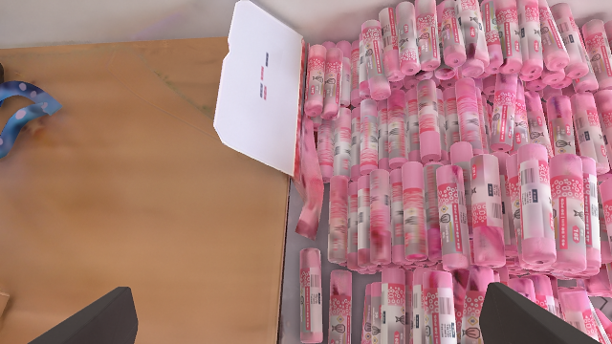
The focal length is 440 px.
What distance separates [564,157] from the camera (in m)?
0.46

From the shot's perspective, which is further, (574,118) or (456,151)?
(574,118)

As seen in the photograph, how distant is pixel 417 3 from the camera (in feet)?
2.11

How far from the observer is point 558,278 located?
559 millimetres

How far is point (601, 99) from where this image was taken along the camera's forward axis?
24.13 inches

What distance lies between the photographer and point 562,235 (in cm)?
42.3

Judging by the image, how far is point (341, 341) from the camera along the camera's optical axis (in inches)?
21.63

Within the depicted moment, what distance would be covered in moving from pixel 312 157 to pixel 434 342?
310mm

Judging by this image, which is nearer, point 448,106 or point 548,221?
point 548,221

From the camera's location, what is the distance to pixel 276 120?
62.0cm

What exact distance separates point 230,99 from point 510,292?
513 mm

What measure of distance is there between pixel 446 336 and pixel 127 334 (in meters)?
0.39

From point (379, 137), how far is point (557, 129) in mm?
240

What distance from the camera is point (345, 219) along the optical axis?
0.60 m

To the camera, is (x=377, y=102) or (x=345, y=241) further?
(x=377, y=102)

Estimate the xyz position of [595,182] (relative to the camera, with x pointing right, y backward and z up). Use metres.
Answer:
(0.302, -0.463, -0.011)

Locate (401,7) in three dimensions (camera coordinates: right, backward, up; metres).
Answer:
(0.140, -0.651, 0.242)
